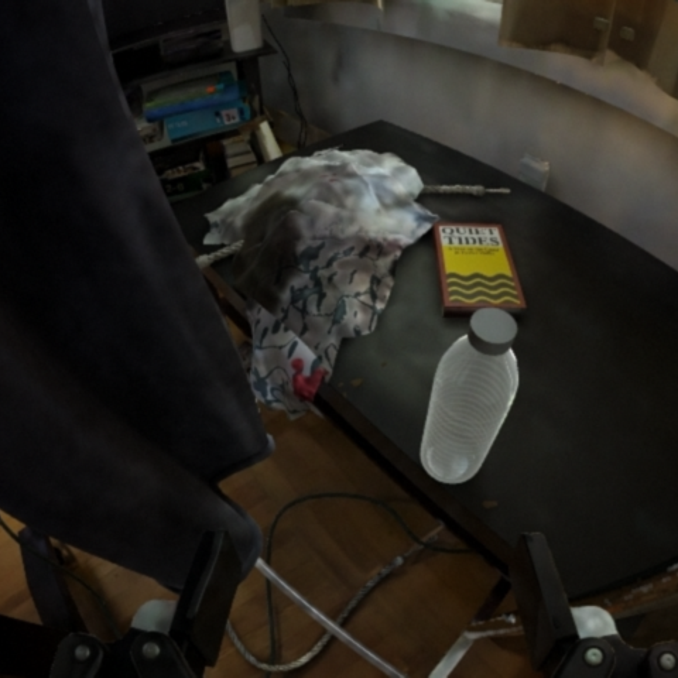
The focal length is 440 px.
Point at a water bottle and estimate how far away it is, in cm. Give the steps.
Location: (465, 437)
Opposite edges: (430, 400), (501, 423)
Size in the image = √((501 − 430)² + (423 − 400)²) = 75 px
Actual size ≈ 5.6 cm
Distance = focal length × actual size / size in the image = 440 × 5.6 / 75 = 32.9 cm
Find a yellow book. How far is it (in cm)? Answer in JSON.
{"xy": [483, 271], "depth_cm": 56.4}
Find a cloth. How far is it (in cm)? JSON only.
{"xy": [297, 294], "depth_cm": 52.1}
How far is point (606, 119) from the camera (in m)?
0.750
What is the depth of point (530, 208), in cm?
71.0
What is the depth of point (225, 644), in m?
0.627
